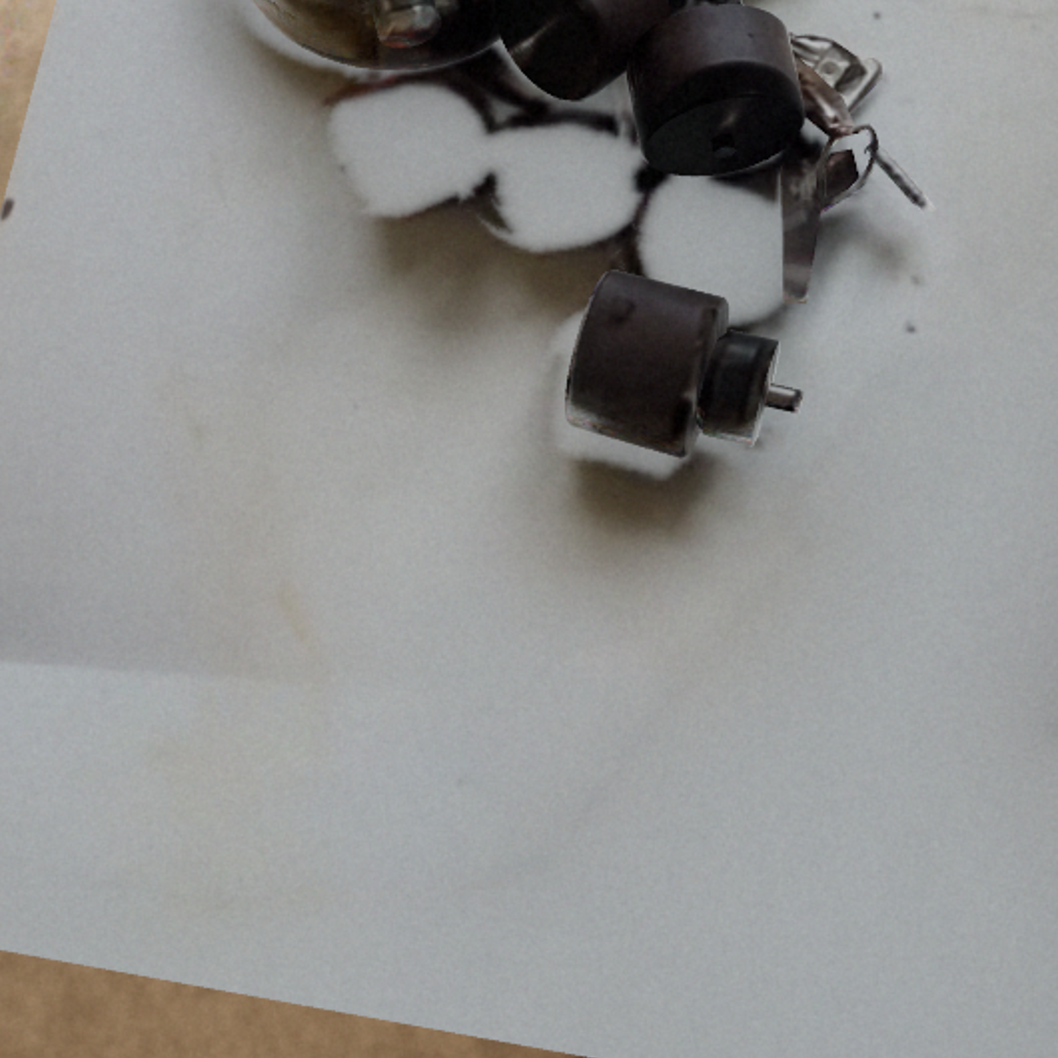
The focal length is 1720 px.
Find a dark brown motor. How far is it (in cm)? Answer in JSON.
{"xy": [639, 348], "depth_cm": 36.4}
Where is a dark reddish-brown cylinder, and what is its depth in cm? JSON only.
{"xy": [583, 16], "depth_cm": 39.3}
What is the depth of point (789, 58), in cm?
39.3
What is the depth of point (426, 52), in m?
0.428
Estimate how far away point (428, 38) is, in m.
0.412
